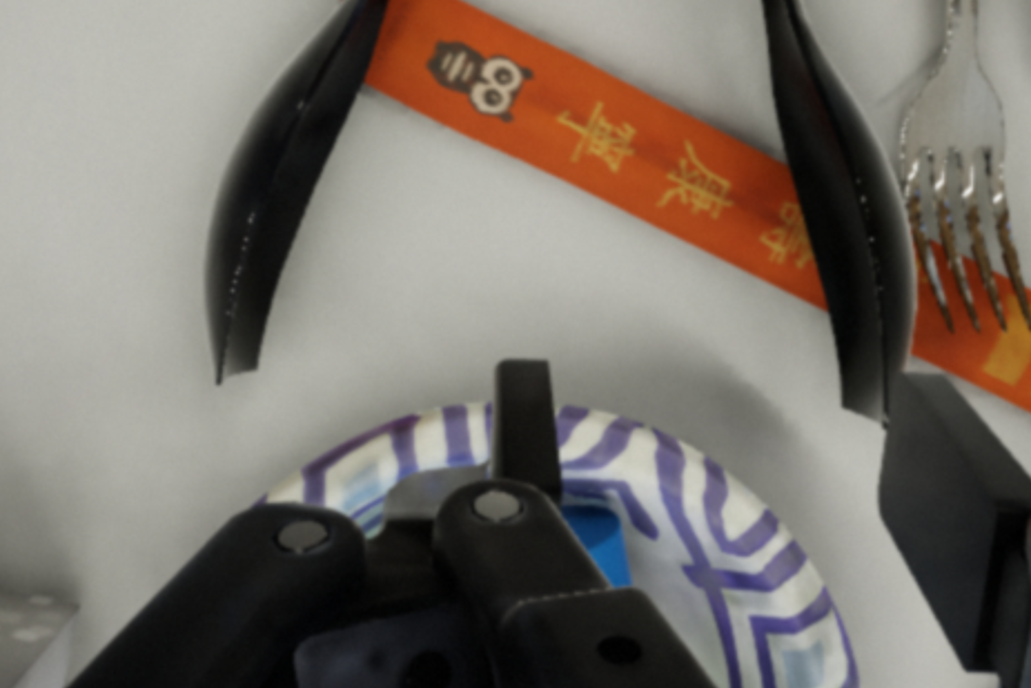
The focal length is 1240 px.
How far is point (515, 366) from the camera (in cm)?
15.9
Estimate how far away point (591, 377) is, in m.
0.291
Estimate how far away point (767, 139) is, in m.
0.292
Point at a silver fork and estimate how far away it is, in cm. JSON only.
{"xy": [931, 125], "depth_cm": 29.2}
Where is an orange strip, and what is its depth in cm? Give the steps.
Pixel: (533, 114)
Edge pixels: (587, 191), (638, 89)
Apparent size = √((638 − 587)² + (191 − 89)²) = 114 px
Actual size ≈ 2.6 cm
Distance from the camera = focal length × actual size ÷ apparent size = 1240 × 2.6 ÷ 114 = 28.3 cm
